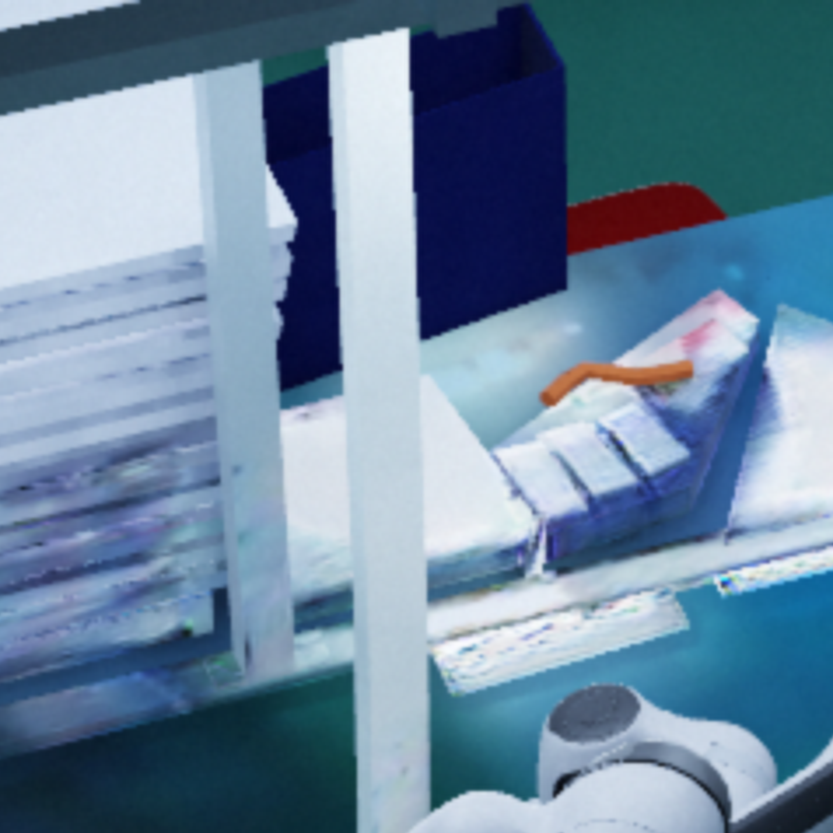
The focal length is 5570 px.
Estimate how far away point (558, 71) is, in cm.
504.4
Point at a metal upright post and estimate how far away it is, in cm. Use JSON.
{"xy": [376, 141], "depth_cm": 391.6}
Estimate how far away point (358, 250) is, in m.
3.975
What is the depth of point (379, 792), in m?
4.345
